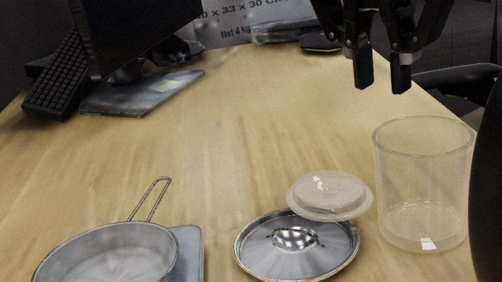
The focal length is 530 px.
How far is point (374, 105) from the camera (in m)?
0.809
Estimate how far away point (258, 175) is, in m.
0.655
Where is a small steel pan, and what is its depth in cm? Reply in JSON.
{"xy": [126, 253], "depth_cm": 49.0}
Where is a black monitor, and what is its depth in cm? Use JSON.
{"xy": [138, 21], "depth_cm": 93.2}
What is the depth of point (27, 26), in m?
1.308
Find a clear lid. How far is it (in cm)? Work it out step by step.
Position in the image: (309, 193)
Edges: (285, 196), (373, 196)
Span in the image = 373 - 285 = 88 px
Real span ≈ 9.0 cm
Depth = focal length × real span / span in the image = 530 × 9.0 / 88 = 54.2 cm
